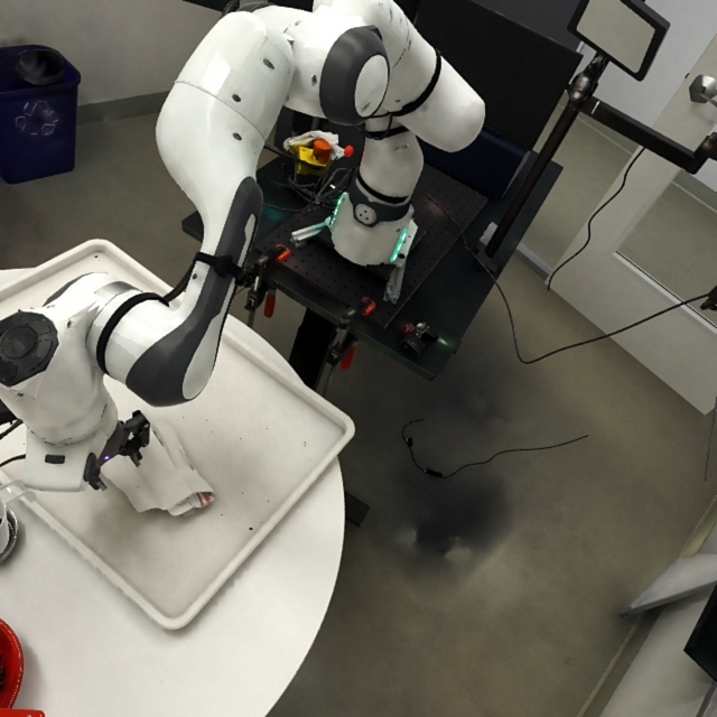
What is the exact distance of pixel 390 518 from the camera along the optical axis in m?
1.812

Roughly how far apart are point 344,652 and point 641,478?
4.207 feet

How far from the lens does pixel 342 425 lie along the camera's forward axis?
1077 millimetres

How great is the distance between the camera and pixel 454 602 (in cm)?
170.0

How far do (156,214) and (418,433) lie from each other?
1.333 meters

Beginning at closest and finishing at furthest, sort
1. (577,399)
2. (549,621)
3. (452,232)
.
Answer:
1. (452,232)
2. (549,621)
3. (577,399)

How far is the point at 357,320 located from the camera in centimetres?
116.4

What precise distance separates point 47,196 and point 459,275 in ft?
5.679

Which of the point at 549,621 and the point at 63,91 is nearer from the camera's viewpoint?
the point at 549,621

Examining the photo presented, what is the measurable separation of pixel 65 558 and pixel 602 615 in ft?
5.139

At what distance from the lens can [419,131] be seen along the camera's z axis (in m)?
0.972

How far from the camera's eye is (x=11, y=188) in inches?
88.51

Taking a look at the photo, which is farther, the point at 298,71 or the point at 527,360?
the point at 527,360

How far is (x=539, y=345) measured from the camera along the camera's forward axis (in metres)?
2.499

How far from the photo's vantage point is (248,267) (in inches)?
46.65

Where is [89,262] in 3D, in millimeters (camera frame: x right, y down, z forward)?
(-524, -186, 1172)

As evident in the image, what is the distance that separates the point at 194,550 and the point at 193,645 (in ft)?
0.423

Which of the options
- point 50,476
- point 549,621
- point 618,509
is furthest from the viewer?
point 618,509

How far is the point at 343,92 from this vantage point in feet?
2.224

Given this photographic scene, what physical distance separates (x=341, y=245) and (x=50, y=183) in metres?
1.665

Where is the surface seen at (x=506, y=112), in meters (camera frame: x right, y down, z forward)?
(0.363, -0.601, 1.475)

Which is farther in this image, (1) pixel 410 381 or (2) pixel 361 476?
(1) pixel 410 381

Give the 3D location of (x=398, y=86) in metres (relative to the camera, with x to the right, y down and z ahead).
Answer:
(0.057, -0.391, 0.868)
